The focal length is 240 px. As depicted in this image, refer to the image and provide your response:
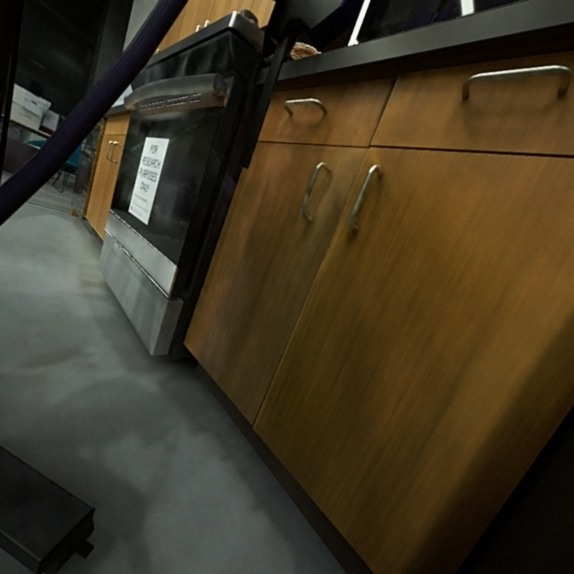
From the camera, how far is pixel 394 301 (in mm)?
361

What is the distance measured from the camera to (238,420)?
0.64 metres

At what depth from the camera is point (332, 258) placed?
432 mm

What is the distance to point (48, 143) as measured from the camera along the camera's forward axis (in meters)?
0.11

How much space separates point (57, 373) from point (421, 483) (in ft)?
2.63

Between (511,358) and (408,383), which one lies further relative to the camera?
(408,383)

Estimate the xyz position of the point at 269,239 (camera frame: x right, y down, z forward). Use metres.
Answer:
(-0.040, -0.108, 0.540)

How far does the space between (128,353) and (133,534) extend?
1.605ft

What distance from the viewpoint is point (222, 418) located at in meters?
0.65

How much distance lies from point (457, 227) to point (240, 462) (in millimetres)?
635

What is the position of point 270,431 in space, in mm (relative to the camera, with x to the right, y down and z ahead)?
(-33, 294, 482)

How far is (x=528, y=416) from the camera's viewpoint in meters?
0.27

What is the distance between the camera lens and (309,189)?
0.43 meters

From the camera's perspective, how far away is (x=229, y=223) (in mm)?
636

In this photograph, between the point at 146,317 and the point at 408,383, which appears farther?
the point at 146,317

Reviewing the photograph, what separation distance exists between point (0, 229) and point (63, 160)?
74.23 inches

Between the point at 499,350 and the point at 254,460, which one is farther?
the point at 254,460
